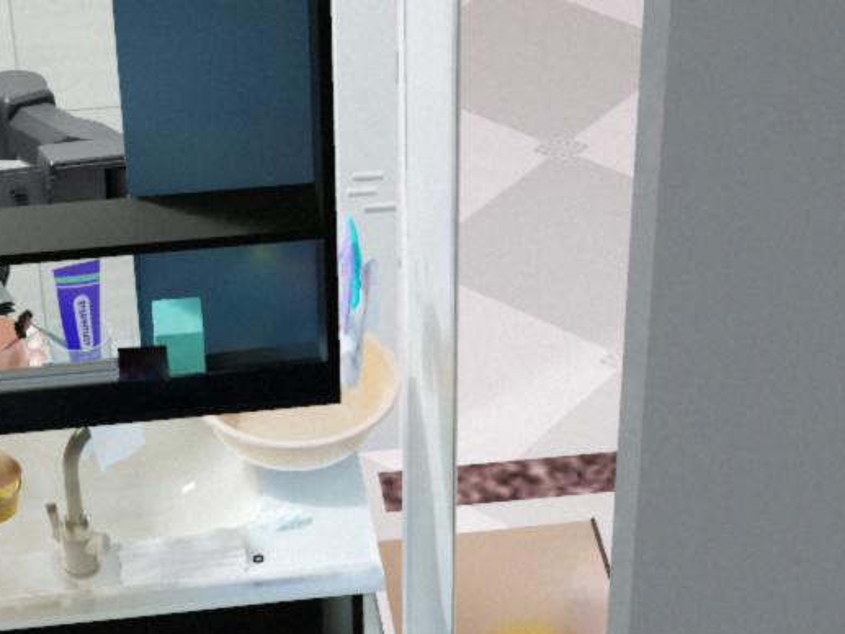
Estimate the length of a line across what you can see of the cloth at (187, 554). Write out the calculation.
Actual span ≈ 17.1 cm
Endpoints: (121, 561), (245, 549)
Apparent span = √((245 - 121)² + (561 - 549)²) = 125 px
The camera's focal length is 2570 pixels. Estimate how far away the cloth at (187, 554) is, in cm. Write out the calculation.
Depth = focal length × actual span / apparent span = 2570 × 17.1 / 125 = 351.6 cm
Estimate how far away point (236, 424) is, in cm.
376.6
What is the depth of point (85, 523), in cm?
346.1
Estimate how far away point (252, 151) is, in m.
3.188
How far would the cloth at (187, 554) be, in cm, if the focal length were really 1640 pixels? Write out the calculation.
Depth = focal length × actual span / apparent span = 1640 × 17.1 / 125 = 224.4 cm
